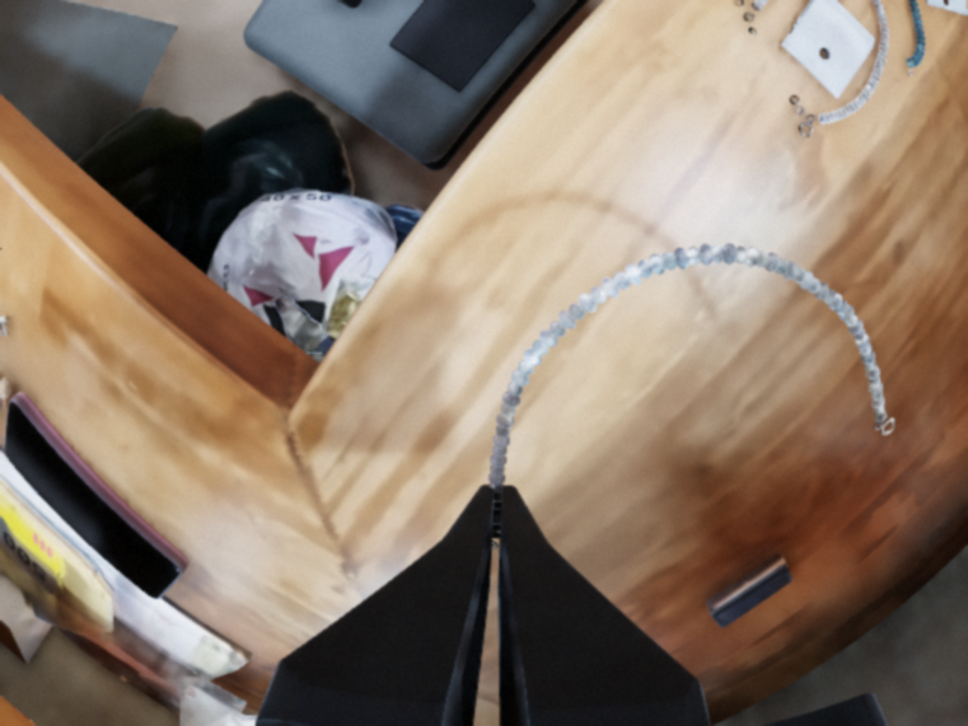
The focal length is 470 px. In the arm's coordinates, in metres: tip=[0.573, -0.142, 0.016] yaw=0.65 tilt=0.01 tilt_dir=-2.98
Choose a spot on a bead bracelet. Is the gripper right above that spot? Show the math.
Bead bracelet: pixel (881, 14)
Where the gripper would land: (504, 383)
Offset right in the picture ~ 0.142 m
Offset up in the picture ~ 0.162 m
Picture right, in the arm's axes = (cos(yaw), sin(yaw)) = (cos(0.65), sin(0.65)) = (0.796, 0.605)
Picture up, in the arm's axes = (-sin(yaw), cos(yaw)) = (-0.605, 0.796)
Move = offset right * picture right + offset up * picture up = 0.142 * (0.796, 0.605) + 0.162 * (-0.605, 0.796) = (0.015, 0.215) m
Target = tip + move = (0.573, -0.142) + (0.015, 0.215) = (0.588, 0.073) m
Length of the move = sqrt(0.015**2 + 0.215**2) = 0.216 m
Lined up (within 0.02 m)? 0.216 >= 0.02, so no
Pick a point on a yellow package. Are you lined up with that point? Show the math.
Yellow package: pixel (50, 590)
Where the gripper would land: (504, 383)
Offset right in the picture ~ -0.359 m
Offset up in the picture ~ -0.194 m
Picture right, in the arm's axes = (cos(yaw), sin(yaw)) = (cos(0.65), sin(0.65)) = (0.796, 0.605)
Picture up, in the arm's axes = (-sin(yaw), cos(yaw)) = (-0.605, 0.796)
Move = offset right * picture right + offset up * picture up = -0.359 * (0.796, 0.605) + (-0.194) * (-0.605, 0.796) = (-0.168, -0.372) m
Target = tip + move = (0.573, -0.142) + (-0.168, -0.372) = (0.405, -0.514) m
Length of the move = sqrt((-0.168)**2 + (-0.372)**2) = 0.408 m
Lined up (within 0.02 m)? 0.408 >= 0.02, so no
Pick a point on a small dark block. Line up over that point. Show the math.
Small dark block: pixel (761, 578)
Where the gripper would land: (504, 383)
Offset right in the picture ~ 0.143 m
Offset up in the picture ~ -0.108 m
Picture right, in the arm's axes = (cos(yaw), sin(yaw)) = (cos(0.65), sin(0.65)) = (0.796, 0.605)
Picture up, in the arm's axes = (-sin(yaw), cos(yaw)) = (-0.605, 0.796)
Move = offset right * picture right + offset up * picture up = 0.143 * (0.796, 0.605) + (-0.108) * (-0.605, 0.796) = (0.179, 0.001) m
Target = tip + move = (0.573, -0.142) + (0.179, 0.001) = (0.752, -0.141) m
Length of the move = sqrt(0.179**2 + 0.001**2) = 0.179 m
Already lined up (within 0.02 m)? 0.179 >= 0.02, so no
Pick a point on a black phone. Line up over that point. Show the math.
Black phone: pixel (118, 546)
Where the gripper would land: (504, 383)
Offset right in the picture ~ -0.247 m
Offset up in the picture ~ -0.130 m
Picture right, in the arm's axes = (cos(yaw), sin(yaw)) = (cos(0.65), sin(0.65)) = (0.796, 0.605)
Picture up, in the arm's axes = (-sin(yaw), cos(yaw)) = (-0.605, 0.796)
Move = offset right * picture right + offset up * picture up = -0.247 * (0.796, 0.605) + (-0.130) * (-0.605, 0.796) = (-0.118, -0.253) m
Target = tip + move = (0.573, -0.142) + (-0.118, -0.253) = (0.455, -0.395) m
Length of the move = sqrt((-0.118)**2 + (-0.253)**2) = 0.279 m
Already lined up (within 0.02 m)? 0.279 >= 0.02, so no
